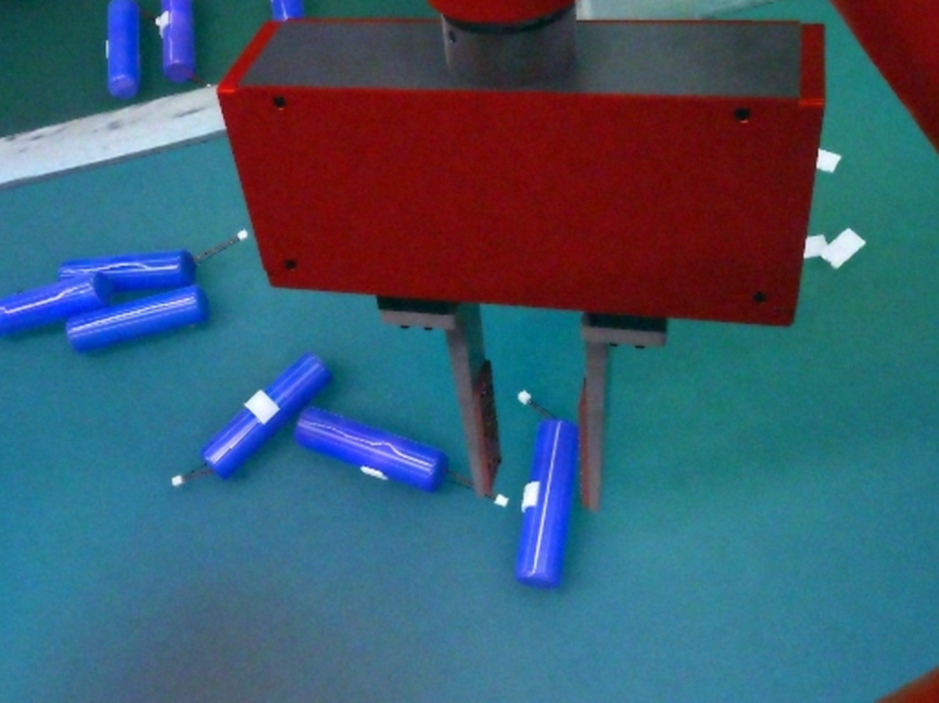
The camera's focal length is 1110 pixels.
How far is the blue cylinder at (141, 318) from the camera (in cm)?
52.8
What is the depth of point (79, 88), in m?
0.676
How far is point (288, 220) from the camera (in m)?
0.341
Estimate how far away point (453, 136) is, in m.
0.304
